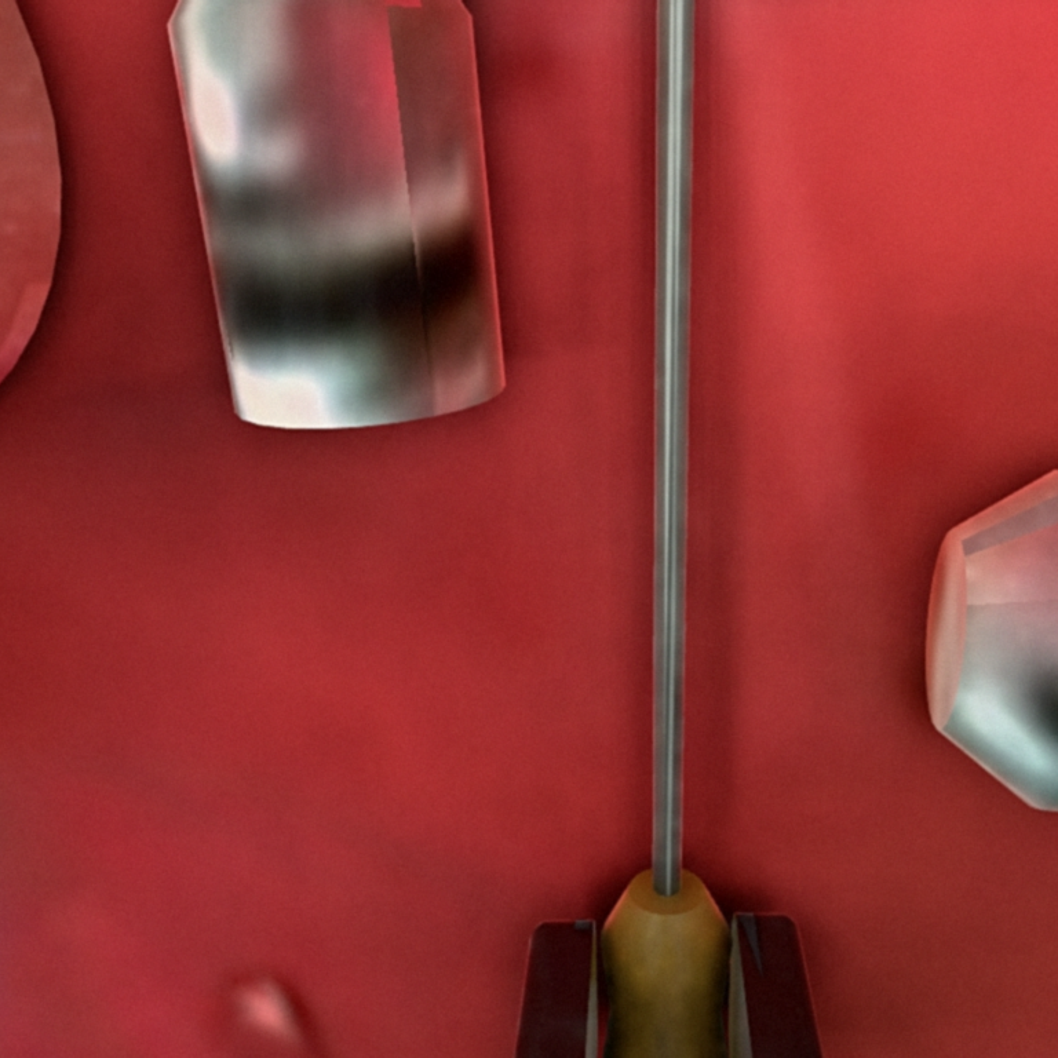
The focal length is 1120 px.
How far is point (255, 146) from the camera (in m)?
0.08
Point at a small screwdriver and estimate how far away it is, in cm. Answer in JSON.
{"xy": [667, 923], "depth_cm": 11.2}
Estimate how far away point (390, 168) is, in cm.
8.2
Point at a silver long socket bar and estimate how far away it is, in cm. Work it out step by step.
Location: (325, 141)
Edge pixels: (201, 219), (487, 193)
Span in the image = √((487 − 201)² + (219 − 193)²) = 287 px
Real span ≈ 2.2 cm
Distance from the camera = focal length × real span ÷ span in the image = 1120 × 2.2 ÷ 287 = 8.6 cm
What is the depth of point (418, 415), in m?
0.09
